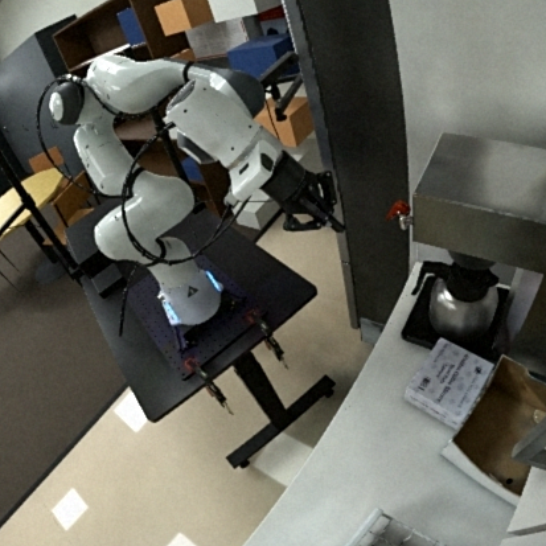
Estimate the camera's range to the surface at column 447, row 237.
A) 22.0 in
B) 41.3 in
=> A) 22.0 in
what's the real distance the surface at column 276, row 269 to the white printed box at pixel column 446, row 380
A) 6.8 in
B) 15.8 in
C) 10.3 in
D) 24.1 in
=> D) 24.1 in
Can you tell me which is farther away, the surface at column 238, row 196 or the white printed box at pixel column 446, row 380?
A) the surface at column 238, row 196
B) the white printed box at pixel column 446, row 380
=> B) the white printed box at pixel column 446, row 380
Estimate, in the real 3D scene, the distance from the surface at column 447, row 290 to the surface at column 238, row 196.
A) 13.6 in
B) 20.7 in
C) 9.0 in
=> B) 20.7 in
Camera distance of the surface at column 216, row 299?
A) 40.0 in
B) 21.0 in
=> A) 40.0 in
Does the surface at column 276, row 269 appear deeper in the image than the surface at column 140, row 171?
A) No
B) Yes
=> B) Yes
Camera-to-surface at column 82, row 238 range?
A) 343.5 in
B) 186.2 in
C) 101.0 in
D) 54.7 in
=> D) 54.7 in
